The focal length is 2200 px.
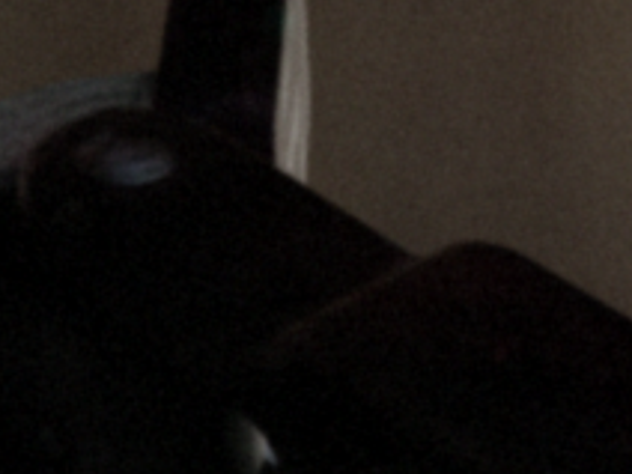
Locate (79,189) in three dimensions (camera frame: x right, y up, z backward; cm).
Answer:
(-1.2, 0.2, -11.3)

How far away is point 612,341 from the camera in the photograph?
94 millimetres

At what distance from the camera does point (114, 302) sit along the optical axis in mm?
110

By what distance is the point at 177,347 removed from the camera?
107 millimetres

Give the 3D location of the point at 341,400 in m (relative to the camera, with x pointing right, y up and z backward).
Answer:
(0.001, -0.007, -0.096)

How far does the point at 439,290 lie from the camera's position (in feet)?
0.321

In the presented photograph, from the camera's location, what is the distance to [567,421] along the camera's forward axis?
90 mm

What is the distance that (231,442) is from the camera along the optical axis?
0.122 meters

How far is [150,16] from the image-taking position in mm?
1353

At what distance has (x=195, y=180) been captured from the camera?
0.373 feet

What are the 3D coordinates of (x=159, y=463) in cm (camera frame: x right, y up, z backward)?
(-0.8, -1.2, -12.1)

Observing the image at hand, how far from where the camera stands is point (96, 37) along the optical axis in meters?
1.369
